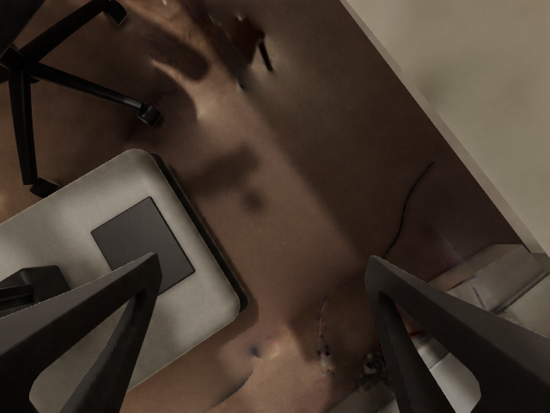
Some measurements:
Tell me the distance from the viewpoint to the chair located at <17, 15>. Tell me briefly. I'd say 469 mm.
Which one is closer to the lens, the spot at <372, 218> or the spot at <42, 304>, in this image? Tell me briefly. The nearer one is the spot at <42, 304>.
If I'm looking through this camera, how far away is the spot at <113, 15>? Tell me briefly. Estimated at 820 mm.
